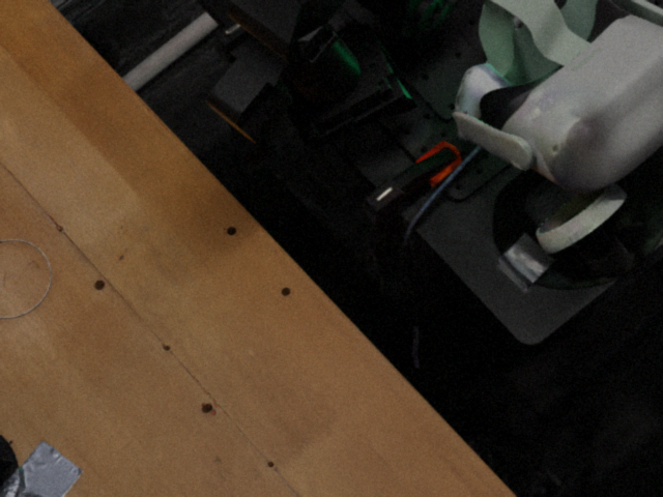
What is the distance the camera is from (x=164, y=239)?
5.308 feet

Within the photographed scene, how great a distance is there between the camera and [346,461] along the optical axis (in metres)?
1.528

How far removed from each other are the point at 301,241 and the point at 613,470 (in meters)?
0.540

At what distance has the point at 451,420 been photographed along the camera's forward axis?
2431mm

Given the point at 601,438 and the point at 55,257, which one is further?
the point at 601,438

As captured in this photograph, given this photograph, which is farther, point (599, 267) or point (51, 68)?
point (51, 68)

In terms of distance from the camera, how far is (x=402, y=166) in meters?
1.654

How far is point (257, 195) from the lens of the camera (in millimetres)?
2481

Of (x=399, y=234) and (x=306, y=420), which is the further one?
(x=399, y=234)

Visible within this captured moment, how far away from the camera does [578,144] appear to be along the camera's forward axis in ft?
4.654

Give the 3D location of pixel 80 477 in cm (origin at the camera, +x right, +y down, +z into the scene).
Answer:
(-22.3, 20.4, 153.2)

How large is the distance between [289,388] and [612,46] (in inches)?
16.45

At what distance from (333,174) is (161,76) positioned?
1.187 feet

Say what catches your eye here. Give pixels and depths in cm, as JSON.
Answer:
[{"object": "clamp", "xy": [381, 201], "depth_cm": 159.3}]

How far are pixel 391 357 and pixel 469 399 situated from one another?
0.148 metres

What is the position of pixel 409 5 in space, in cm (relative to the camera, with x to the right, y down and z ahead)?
(7.0, -21.7, 154.2)

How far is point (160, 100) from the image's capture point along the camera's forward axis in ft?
8.683

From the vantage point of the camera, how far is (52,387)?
5.138ft
